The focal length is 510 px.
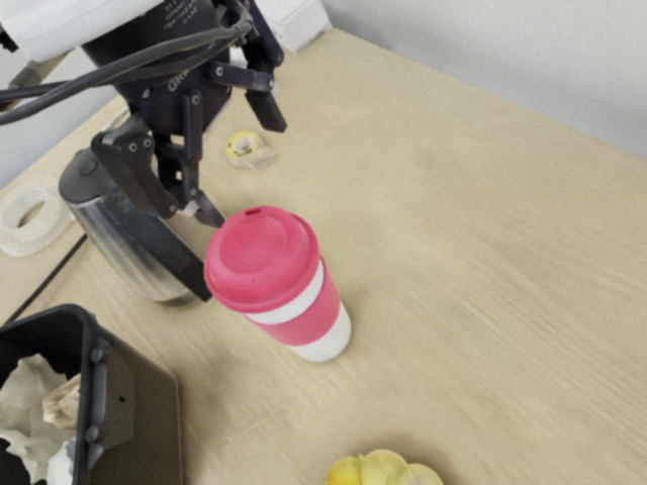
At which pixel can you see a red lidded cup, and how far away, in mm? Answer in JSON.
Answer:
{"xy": [259, 268], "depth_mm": 385}

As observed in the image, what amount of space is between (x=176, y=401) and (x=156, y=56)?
43.5 centimetres

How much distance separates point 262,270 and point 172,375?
0.24 metres

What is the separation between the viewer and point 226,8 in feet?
1.06

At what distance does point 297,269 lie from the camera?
0.39 m

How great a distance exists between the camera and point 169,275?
22.18 inches

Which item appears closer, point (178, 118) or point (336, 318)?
point (178, 118)

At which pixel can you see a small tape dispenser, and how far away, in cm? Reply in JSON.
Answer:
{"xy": [241, 160], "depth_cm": 70.1}

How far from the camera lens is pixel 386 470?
1.315ft

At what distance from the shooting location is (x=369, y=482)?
39.7cm

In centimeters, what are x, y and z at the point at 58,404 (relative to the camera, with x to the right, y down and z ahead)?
(-23.0, 14.1, 44.1)

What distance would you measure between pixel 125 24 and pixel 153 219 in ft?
0.79

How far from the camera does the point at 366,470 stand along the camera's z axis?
1.330 ft

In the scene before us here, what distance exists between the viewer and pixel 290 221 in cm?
40.4

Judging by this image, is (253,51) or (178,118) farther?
(253,51)

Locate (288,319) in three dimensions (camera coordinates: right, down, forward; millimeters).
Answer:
(-29, 64, 421)

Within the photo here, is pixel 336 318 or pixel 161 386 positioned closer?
pixel 336 318

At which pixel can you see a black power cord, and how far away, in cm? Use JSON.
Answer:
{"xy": [55, 273], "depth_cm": 69.5}

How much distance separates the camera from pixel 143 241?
1.522ft

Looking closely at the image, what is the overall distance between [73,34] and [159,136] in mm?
131
